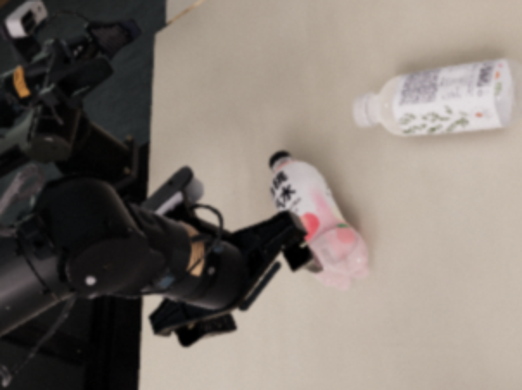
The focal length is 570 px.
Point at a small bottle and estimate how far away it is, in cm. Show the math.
Position in the image: (462, 94)
Edge pixels: (441, 67), (448, 132)
Size in pixels = sqrt((448 - 441)**2 + (132 - 67)**2) = 65 px
Actual size ~ 7.0 cm
Depth = focal length * actual size / size in pixels = 570 * 7.0 / 65 = 61.4 cm
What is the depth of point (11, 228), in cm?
34.8
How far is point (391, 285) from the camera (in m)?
0.609
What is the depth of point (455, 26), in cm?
70.9
